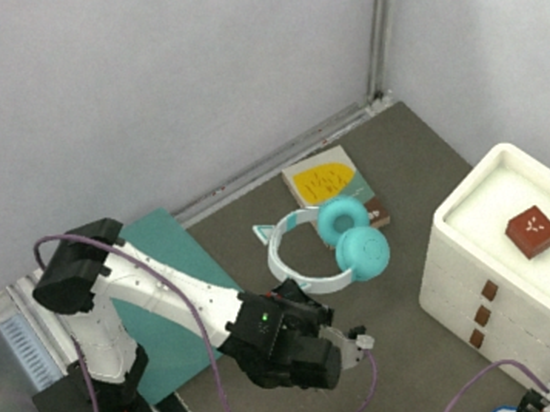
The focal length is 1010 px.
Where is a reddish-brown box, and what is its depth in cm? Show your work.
Pixel: (539, 230)
Edge pixels: (517, 215), (546, 248)
Size in the image = √((546 - 517)² + (248 - 215)²) = 44 px
Physical size ≈ 6.7 cm
Depth = focal length · physical size / size in the image = 1010 · 6.7 / 44 = 153.8 cm
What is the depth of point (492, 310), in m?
1.620
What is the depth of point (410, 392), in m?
1.667
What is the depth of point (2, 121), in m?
1.501
